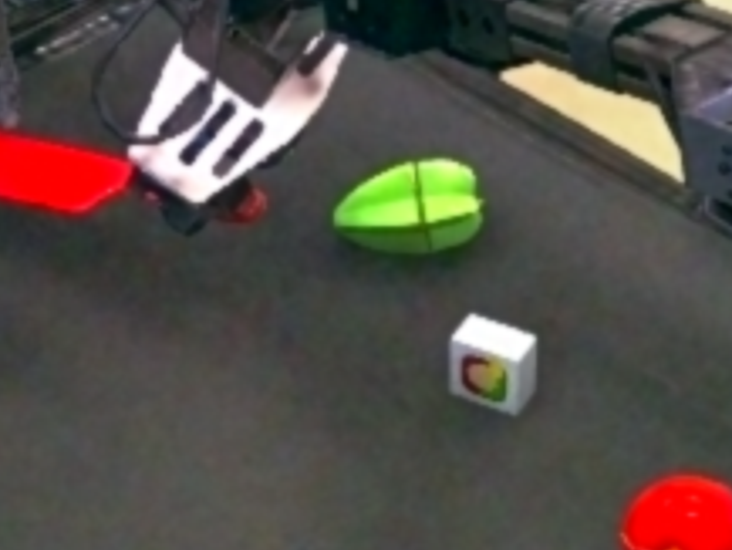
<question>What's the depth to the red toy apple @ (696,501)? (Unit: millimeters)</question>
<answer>The range from the camera to the red toy apple @ (696,501) is 1094 mm.</answer>
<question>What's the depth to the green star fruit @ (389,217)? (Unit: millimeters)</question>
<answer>The range from the camera to the green star fruit @ (389,217) is 1298 mm.</answer>
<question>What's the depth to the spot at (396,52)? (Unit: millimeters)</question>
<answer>The range from the camera to the spot at (396,52) is 936 mm.</answer>
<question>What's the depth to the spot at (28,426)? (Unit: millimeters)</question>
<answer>The range from the camera to the spot at (28,426) is 1218 mm.</answer>
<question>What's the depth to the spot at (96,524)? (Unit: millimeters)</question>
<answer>The range from the camera to the spot at (96,524) is 1165 mm.</answer>
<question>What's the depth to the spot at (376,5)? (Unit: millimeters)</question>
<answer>The range from the camera to the spot at (376,5) is 934 mm.</answer>
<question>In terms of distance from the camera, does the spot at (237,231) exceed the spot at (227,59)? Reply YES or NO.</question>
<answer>YES.</answer>
